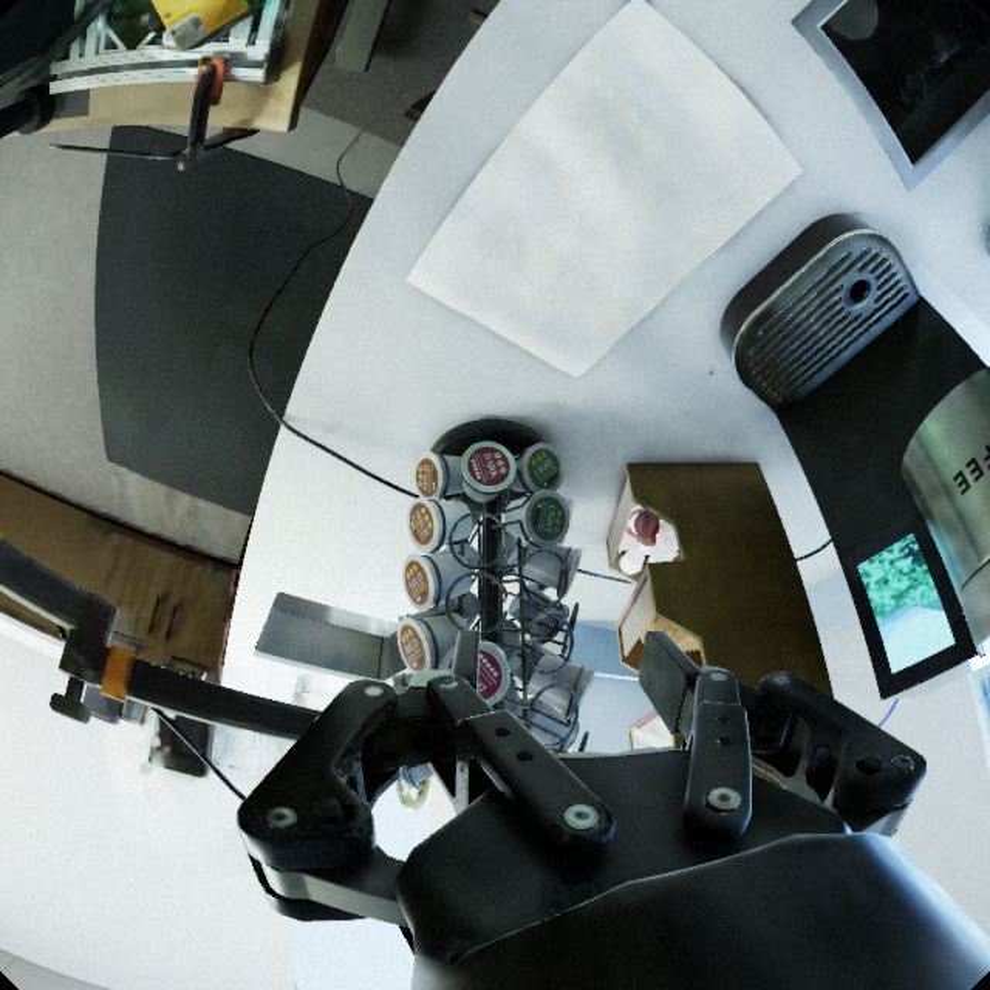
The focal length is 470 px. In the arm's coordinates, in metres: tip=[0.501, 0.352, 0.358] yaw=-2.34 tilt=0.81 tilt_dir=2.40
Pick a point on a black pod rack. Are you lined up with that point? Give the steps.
Black pod rack: pixel (492, 542)
Going straight down, the gripper lands at: (523, 267)
Offset right in the image ≈ -0.014 m
Offset up in the image ≈ -0.234 m
Image right, in the arm's axes = (cos(yaw), sin(yaw)) = (cos(-2.34), sin(-2.34)) = (-0.696, -0.718)
Image up, in the arm's axes = (-sin(yaw), cos(yaw)) = (0.718, -0.696)
Move = offset right · image right + offset up · image up = -0.014 · (-0.696, -0.718) + (-0.234) · (0.718, -0.696) = (-0.158, 0.173) m
Target = tip + move = (0.501, 0.352) + (-0.158, 0.173) = (0.343, 0.525) m
Distance to move = √((-0.158)² + 0.173²) = 0.234 m
Lined up (within 0.02 m)? 0.234 ≥ 0.02, so no
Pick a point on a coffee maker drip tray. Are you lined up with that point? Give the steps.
Coffee maker drip tray: pixel (800, 248)
Going straight down, the gripper lands at: (523, 267)
Offset right in the image ≈ 0.222 m
Offset up in the image ≈ 0.064 m
Image right, in the arm's axes = (cos(yaw), sin(yaw)) = (cos(-2.34), sin(-2.34)) = (-0.696, -0.718)
Image up, in the arm's axes = (-sin(yaw), cos(yaw)) = (0.718, -0.696)
Move = offset right · image right + offset up · image up = 0.222 · (-0.696, -0.718) + 0.064 · (0.718, -0.696) = (-0.109, -0.204) m
Target = tip + move = (0.501, 0.352) + (-0.109, -0.204) = (0.392, 0.148) m
Distance to move = √((-0.109)² + (-0.204)²) = 0.231 m
Lined up (within 0.02 m)? 0.231 ≥ 0.02, so no
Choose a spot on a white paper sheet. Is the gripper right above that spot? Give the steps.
White paper sheet: pixel (684, 184)
Going straight down, the gripper lands at: (523, 267)
Offset right in the image ≈ 0.112 m
Offset up in the image ≈ 0.088 m
Image right, in the arm's axes = (cos(yaw), sin(yaw)) = (cos(-2.34), sin(-2.34)) = (-0.696, -0.718)
Image up, in the arm's axes = (-sin(yaw), cos(yaw)) = (0.718, -0.696)
Move = offset right · image right + offset up · image up = 0.112 · (-0.696, -0.718) + 0.088 · (0.718, -0.696) = (-0.015, -0.142) m
Target = tip + move = (0.501, 0.352) + (-0.015, -0.142) = (0.486, 0.210) m
Distance to move = √((-0.015)² + (-0.142)²) = 0.143 m
Lined up (within 0.02 m)? 0.143 ≥ 0.02, so no
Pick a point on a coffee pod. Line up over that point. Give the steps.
Coffee pod: pixel (535, 467)
Going straight down, the gripper lands at: (523, 267)
Offset right in the image ≈ 0.023 m
Offset up in the image ≈ -0.172 m
Image right, in the arm's axes = (cos(yaw), sin(yaw)) = (cos(-2.34), sin(-2.34)) = (-0.696, -0.718)
Image up, in the arm's axes = (-sin(yaw), cos(yaw)) = (0.718, -0.696)
Move = offset right · image right + offset up · image up = 0.023 · (-0.696, -0.718) + (-0.172) · (0.718, -0.696) = (-0.140, 0.103) m
Target = tip + move = (0.501, 0.352) + (-0.140, 0.103) = (0.361, 0.455) m
Distance to move = √((-0.140)² + 0.103²) = 0.174 m
Lined up to begin with (within 0.02 m)? 0.174 ≥ 0.02, so no
